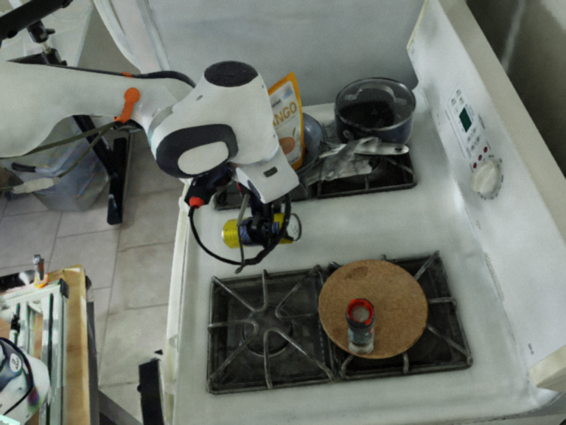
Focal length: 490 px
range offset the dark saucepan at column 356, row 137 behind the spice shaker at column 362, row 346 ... 10.0 inches.
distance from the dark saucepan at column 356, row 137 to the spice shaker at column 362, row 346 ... 17.2 inches.
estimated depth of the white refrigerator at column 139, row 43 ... 42.9 inches.
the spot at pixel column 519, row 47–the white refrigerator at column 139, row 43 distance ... 33.3 inches.
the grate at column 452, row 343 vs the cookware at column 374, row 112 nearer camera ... The grate.
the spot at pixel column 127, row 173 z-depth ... 97.0 inches.
